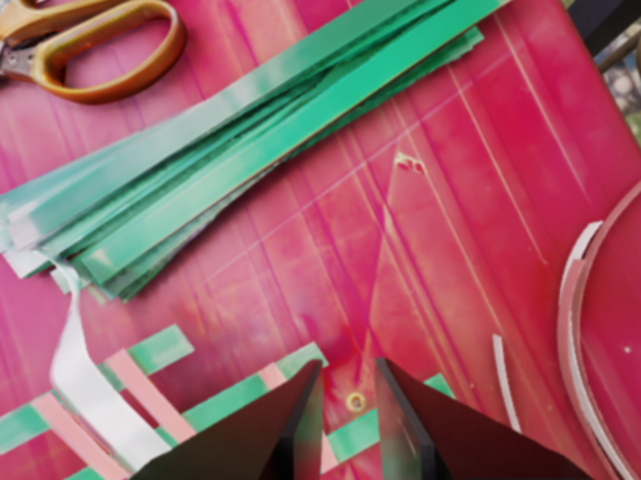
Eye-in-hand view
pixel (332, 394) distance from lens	17.2 centimeters.
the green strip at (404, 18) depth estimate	17.0 centimeters.
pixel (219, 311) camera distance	18.5 centimeters.
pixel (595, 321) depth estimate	15.7 centimeters.
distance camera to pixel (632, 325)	15.4 centimeters.
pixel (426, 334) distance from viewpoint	16.9 centimeters.
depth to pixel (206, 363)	18.3 centimeters.
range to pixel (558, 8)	17.7 centimeters.
